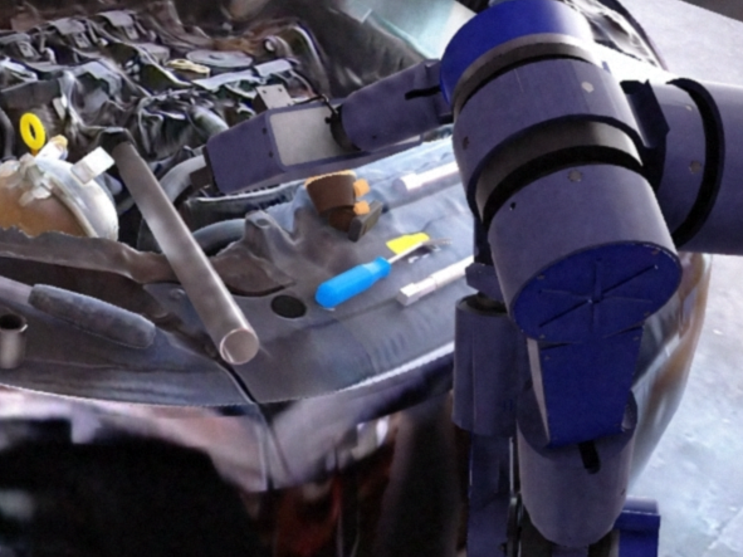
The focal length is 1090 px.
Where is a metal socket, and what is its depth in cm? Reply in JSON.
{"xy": [6, 330], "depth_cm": 84.9}
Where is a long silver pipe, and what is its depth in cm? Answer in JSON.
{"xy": [198, 287], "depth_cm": 95.7}
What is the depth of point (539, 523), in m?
0.749
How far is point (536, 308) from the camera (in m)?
0.515
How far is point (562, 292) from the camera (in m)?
0.506
